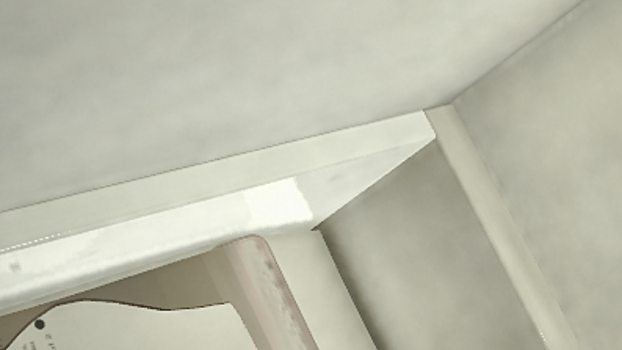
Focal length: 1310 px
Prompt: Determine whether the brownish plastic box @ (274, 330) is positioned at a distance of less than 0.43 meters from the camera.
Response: No.

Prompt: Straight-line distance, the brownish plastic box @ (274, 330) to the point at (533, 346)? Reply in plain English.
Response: The Euclidean distance from the brownish plastic box @ (274, 330) to the point at (533, 346) measures 0.136 meters.

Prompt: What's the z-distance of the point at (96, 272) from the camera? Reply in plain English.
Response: The picture puts the point at (96, 272) at a depth of 0.643 meters.

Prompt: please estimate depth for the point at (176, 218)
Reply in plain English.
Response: The point at (176, 218) has a depth from the camera of 0.616 meters.

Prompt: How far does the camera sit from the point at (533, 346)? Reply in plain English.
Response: The point at (533, 346) has a depth from the camera of 0.699 meters.

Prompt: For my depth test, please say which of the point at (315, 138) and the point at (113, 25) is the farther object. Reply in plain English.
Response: Of the point at (315, 138) and the point at (113, 25), the one farther from the camera is the point at (315, 138).

